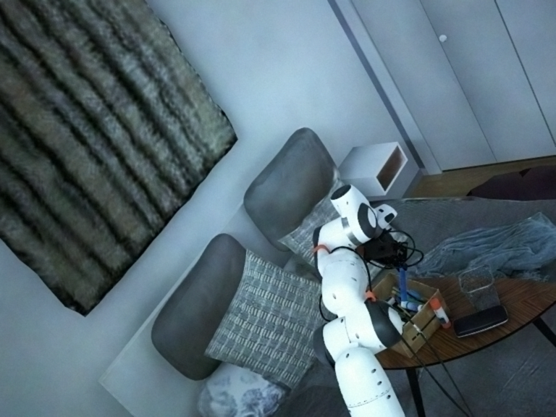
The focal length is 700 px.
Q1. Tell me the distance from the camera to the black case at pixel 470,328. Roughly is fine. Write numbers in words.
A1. two hundred two centimetres

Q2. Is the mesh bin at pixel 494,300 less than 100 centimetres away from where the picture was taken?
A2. no

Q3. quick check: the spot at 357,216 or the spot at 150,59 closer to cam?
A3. the spot at 357,216

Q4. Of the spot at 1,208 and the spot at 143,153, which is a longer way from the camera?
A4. the spot at 143,153

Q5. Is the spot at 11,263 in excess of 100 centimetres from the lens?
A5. yes

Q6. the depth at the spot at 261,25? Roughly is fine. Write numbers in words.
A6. three hundred fifty-eight centimetres

